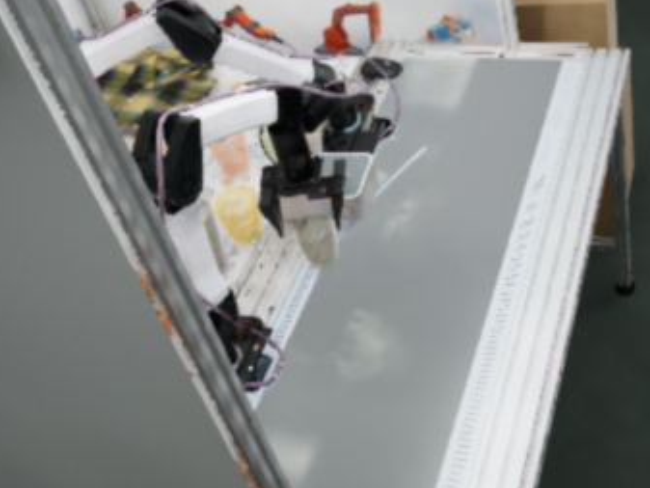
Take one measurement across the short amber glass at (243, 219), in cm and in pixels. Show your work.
Physical span ≈ 11.5 cm
Edge pixels: (228, 187), (255, 242)
Span in pixels = √((255 − 228)² + (242 − 187)²) = 61 px
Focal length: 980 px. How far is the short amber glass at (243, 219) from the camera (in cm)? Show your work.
Distance from the camera = focal length × physical span ÷ span in pixels = 980 × 11.5 ÷ 61 = 184.8 cm
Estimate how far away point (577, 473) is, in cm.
220.8
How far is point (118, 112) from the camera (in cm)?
217.1
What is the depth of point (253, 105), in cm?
149.3
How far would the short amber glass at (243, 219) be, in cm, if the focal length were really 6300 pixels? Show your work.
Distance from the camera = focal length × physical span ÷ span in pixels = 6300 × 11.5 ÷ 61 = 1187.7 cm
